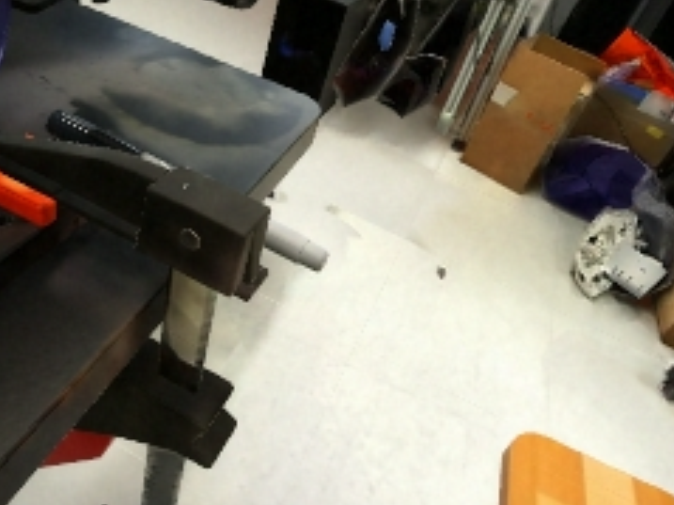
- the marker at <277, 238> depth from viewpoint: 8.3 inches
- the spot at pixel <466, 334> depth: 49.5 inches
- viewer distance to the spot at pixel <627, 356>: 53.5 inches
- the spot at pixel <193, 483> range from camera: 33.8 inches
